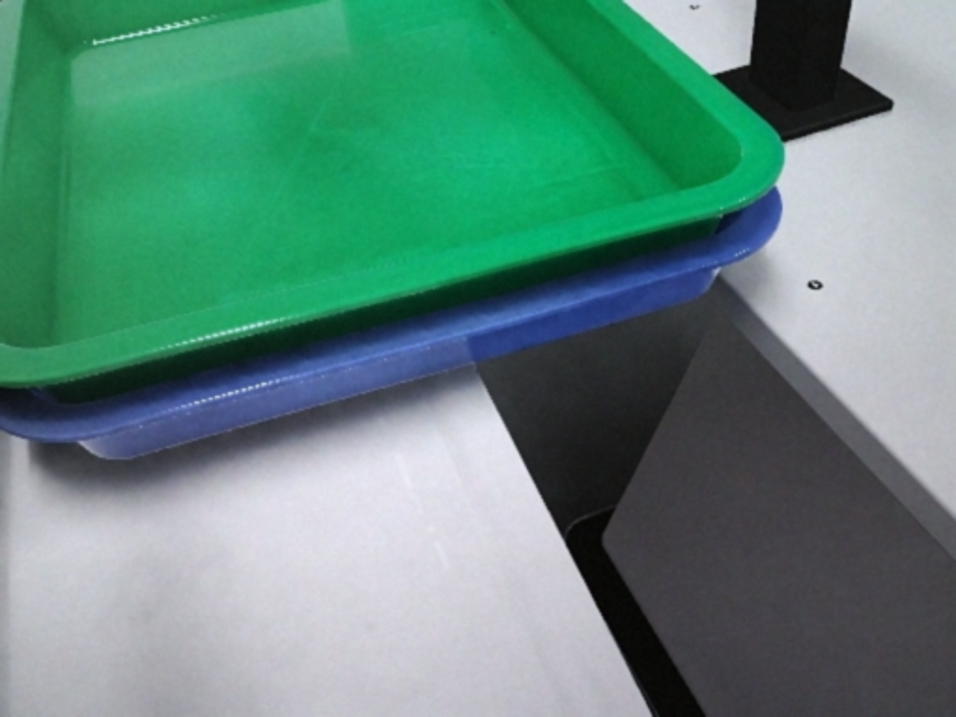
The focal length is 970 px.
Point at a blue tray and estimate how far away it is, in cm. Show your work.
Pixel: (441, 350)
Edge pixels: (15, 435), (771, 239)
Apparent span = sqrt((771 - 15)**2 + (435 - 239)**2) = 781 px
Physical span ~ 22.2 cm
Depth = focal length * physical span / apparent span = 970 * 22.2 / 781 = 27.6 cm
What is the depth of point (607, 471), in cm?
123.4
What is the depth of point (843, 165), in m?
0.382
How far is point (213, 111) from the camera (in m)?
0.413
